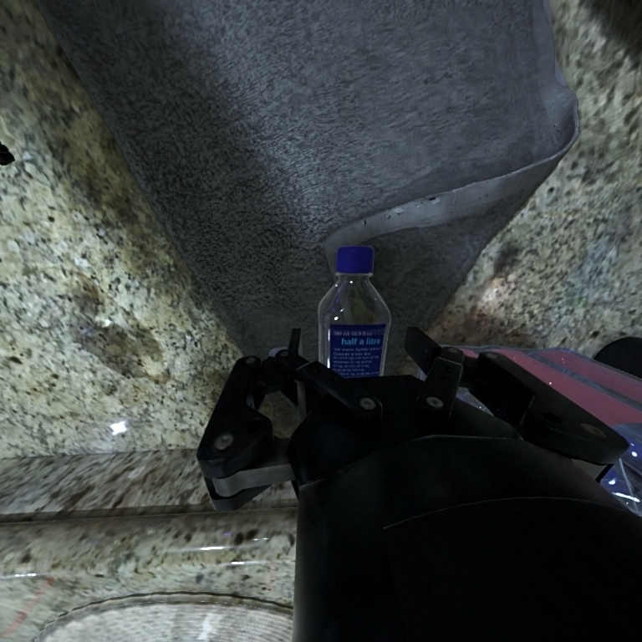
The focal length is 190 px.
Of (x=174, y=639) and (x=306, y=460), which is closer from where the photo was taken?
(x=306, y=460)

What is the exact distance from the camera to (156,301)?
211 millimetres

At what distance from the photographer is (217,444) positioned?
0.06m

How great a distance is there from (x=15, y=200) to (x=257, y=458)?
319mm

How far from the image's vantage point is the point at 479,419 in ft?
0.24

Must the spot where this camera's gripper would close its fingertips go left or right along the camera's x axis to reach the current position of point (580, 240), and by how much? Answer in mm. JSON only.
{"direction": "right", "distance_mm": 244}

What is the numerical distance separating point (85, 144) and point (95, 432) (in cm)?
34.2

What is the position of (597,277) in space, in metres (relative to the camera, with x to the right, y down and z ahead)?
(0.308, -0.048, 0.217)

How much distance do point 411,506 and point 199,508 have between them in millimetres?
301

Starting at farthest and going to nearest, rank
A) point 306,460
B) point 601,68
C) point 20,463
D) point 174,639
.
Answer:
1. point 20,463
2. point 174,639
3. point 601,68
4. point 306,460

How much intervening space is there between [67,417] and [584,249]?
2.144 feet

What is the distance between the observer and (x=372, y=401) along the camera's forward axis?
0.07 meters

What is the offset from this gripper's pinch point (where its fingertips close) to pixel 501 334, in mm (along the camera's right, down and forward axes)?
(194, 8, 65)

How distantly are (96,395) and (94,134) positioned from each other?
284mm

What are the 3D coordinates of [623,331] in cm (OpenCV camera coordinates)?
(37.4, 1.3, 24.1)

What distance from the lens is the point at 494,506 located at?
0.03 metres

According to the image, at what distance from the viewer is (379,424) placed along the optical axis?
2.80 inches

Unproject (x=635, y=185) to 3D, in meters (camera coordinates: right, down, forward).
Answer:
(0.303, -0.131, 0.187)

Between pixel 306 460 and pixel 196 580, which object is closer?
pixel 306 460

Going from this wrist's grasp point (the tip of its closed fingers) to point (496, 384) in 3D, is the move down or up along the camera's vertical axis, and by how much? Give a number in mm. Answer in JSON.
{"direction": "down", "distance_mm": 28}

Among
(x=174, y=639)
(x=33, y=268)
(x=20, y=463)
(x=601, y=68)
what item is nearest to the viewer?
(x=601, y=68)

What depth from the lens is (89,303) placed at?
0.689 ft

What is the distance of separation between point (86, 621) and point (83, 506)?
0.10 meters

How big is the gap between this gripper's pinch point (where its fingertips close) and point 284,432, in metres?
0.20

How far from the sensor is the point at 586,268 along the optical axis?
21.3 centimetres

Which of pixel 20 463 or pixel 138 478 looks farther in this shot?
pixel 20 463

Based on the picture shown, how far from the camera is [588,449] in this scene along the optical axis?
6.4 centimetres
